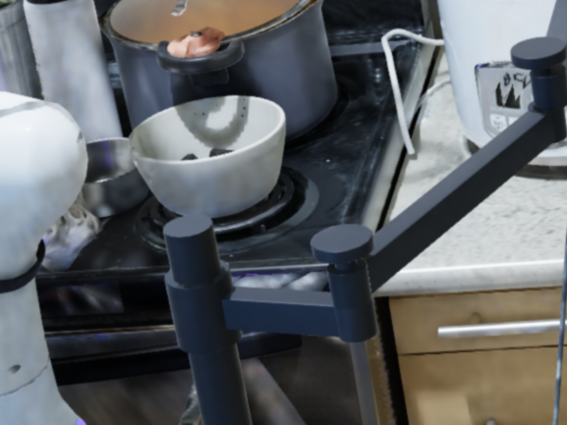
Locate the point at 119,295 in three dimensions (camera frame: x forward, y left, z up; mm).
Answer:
(2351, 156, -79)

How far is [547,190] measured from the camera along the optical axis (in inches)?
97.91

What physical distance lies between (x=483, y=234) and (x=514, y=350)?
4.77 inches

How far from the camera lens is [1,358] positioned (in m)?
2.00

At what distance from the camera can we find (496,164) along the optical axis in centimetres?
170.0

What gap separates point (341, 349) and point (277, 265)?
10.1 centimetres

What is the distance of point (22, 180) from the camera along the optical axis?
1.90 meters

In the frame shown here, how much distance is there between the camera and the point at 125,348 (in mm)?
2334

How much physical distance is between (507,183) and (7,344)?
27.58 inches

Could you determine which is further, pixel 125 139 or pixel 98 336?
pixel 125 139

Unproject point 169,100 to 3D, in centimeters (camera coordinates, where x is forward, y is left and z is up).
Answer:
(252.8, 11.6, 11.4)

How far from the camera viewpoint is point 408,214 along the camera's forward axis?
163.8cm

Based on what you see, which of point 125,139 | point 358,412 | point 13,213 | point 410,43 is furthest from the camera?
point 410,43

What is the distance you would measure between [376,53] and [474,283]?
0.48 meters

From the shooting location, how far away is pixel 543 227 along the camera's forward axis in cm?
241.5

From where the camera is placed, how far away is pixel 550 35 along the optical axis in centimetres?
182.5

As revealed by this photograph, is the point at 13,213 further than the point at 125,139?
No
